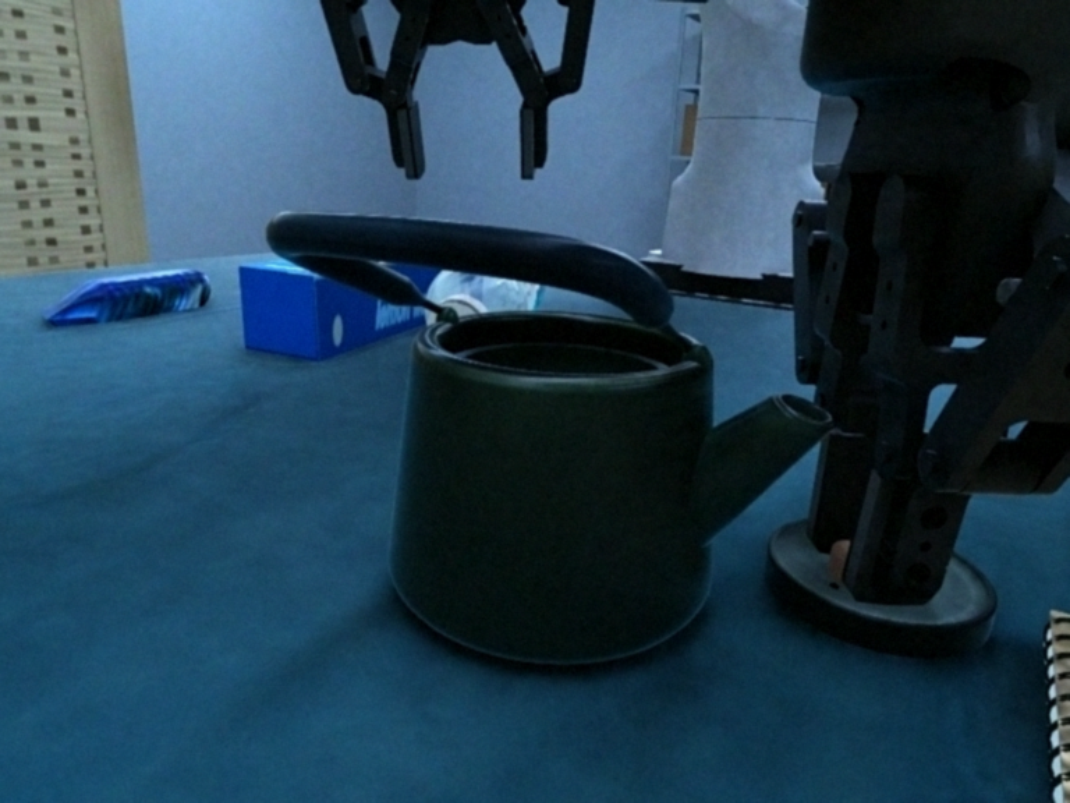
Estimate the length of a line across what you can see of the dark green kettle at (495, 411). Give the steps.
Real size ≈ 12.8 cm
Edge pixels: (266, 226), (710, 585)
Size in pixels = √((710 - 266)² + (585 - 226)²) = 571 px
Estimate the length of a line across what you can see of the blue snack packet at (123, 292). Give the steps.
Real size ≈ 2.9 cm
Edge pixels: (121, 276), (127, 319)
Size in pixels = √((127 - 121)² + (319 - 276)²) = 43 px
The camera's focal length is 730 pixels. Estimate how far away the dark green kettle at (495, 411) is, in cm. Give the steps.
Depth = focal length × real size / size in pixels = 730 × 12.8 / 571 = 16.4 cm
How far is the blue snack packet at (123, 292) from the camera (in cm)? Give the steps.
Depth = focal length × real size / size in pixels = 730 × 2.9 / 43 = 49.2 cm
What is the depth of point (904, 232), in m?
0.156
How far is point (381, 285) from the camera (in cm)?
16.6
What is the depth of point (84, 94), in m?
0.750
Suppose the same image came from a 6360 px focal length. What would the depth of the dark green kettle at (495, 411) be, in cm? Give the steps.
Depth = focal length × real size / size in pixels = 6360 × 12.8 / 571 = 142.6 cm
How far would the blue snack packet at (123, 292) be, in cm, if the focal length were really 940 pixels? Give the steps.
Depth = focal length × real size / size in pixels = 940 × 2.9 / 43 = 63.4 cm
